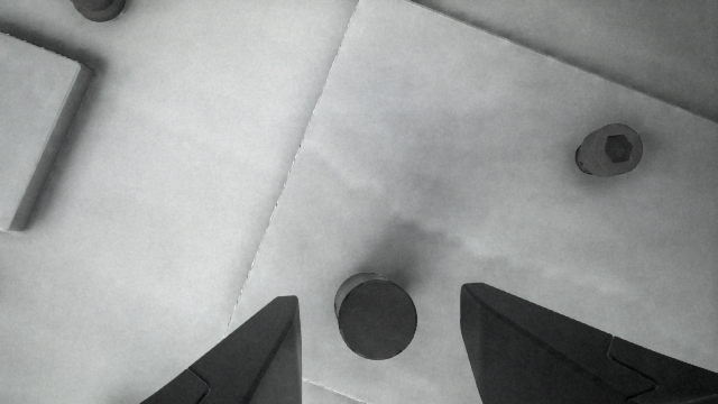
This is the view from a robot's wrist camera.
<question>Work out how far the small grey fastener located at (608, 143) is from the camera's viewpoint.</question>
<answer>14.6 cm</answer>
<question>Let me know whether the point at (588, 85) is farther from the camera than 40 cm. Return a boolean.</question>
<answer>false</answer>
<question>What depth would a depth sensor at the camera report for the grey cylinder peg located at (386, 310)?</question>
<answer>11.4 cm</answer>
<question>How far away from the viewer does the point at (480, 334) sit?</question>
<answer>9.7 cm</answer>
